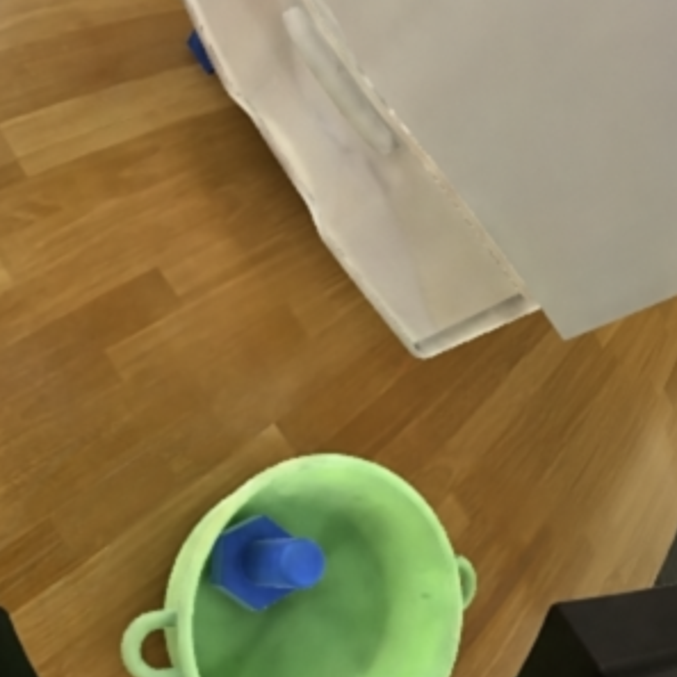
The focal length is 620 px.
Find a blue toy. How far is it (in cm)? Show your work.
Pixel: (242, 571)
Opposite edges: (242, 606), (284, 528)
Apparent size = √((284 − 242)² + (606 − 528)²) = 89 px
Actual size ≈ 4.5 cm
Distance from the camera = focal length × actual size / apparent size = 620 × 4.5 / 89 = 31.3 cm
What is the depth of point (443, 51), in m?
0.109
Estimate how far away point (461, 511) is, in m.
0.388
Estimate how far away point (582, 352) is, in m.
0.505
